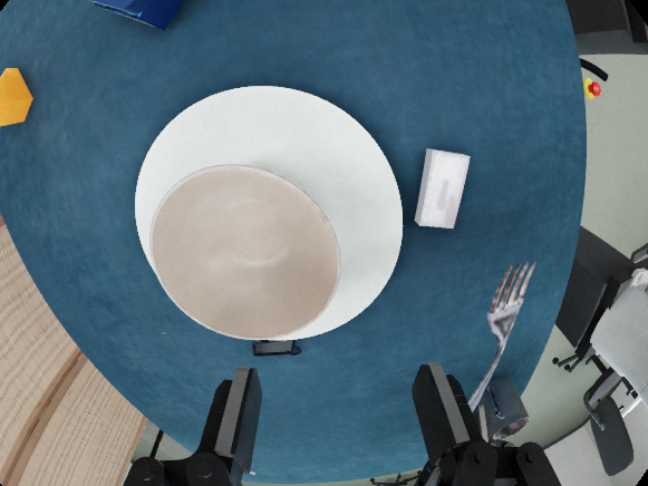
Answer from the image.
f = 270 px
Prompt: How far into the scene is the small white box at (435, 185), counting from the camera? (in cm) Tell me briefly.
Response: Somewhere near 18.2 centimetres.

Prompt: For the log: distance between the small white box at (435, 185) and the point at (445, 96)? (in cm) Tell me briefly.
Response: 6.7 centimetres or so.

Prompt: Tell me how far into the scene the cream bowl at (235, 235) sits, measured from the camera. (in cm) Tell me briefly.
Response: Close to 20.0 centimetres.

